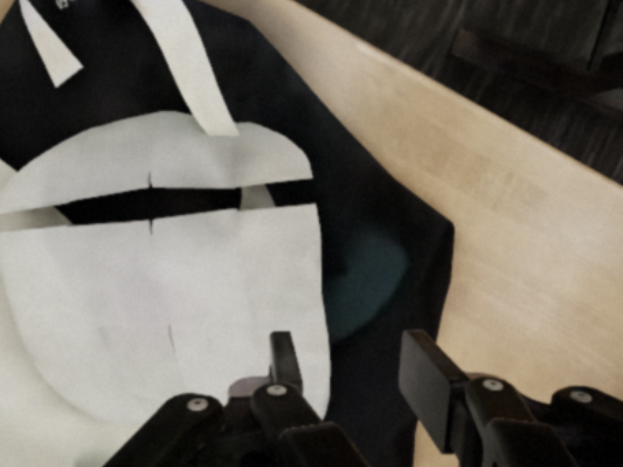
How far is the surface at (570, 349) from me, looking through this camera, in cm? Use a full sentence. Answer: The range from the camera to the surface at (570, 349) is 36 cm.
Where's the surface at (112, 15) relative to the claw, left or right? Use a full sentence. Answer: Relative to the end effector, the surface at (112, 15) falls on the left.
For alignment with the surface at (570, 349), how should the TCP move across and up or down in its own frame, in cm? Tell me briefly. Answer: You'd move 20 cm right and 8 cm down.
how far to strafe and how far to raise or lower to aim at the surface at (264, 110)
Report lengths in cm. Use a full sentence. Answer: In its own frame, the gripper should go toward the surface at (264, 110) by 2 cm left and 9 cm up.
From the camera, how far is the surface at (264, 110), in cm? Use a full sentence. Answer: In this image, the depth of the surface at (264, 110) is roughly 32 cm.
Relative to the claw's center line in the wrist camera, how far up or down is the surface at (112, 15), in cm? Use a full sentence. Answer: The vertical component of the surface at (112, 15)'s offset from the gripper axis, in the wrist image, is 14 cm up.
